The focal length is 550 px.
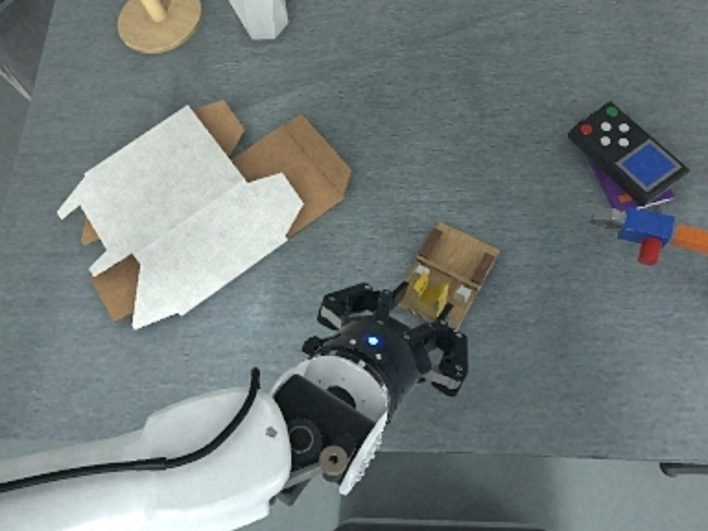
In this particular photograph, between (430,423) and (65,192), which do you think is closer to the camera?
(430,423)

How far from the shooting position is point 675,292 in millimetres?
553

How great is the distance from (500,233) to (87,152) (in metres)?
0.526

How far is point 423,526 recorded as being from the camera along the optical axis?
1126 mm

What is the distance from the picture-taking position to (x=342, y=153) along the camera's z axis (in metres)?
0.655

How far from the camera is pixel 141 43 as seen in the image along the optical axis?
0.744 meters

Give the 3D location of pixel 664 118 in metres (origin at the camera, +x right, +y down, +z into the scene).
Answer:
(0.351, -0.166, 0.622)

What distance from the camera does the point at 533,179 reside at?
0.614 meters

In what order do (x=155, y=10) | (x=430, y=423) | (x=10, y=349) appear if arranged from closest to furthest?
(x=430, y=423) → (x=10, y=349) → (x=155, y=10)

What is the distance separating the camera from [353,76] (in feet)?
2.273

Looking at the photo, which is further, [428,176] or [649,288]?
[428,176]

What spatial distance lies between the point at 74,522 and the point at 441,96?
1.871 feet

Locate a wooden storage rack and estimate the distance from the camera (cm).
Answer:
(166,30), 74.7 cm

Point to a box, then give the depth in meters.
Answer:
(236, 211), 0.604 meters

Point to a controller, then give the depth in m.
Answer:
[616,146], 0.587 m

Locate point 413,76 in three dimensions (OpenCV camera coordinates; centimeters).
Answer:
(7.5, -23.7, 68.2)

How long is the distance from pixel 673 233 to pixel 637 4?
0.366 metres

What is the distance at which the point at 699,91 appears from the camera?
629 mm

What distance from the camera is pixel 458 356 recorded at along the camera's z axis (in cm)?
45.7

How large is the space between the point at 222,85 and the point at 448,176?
323 mm
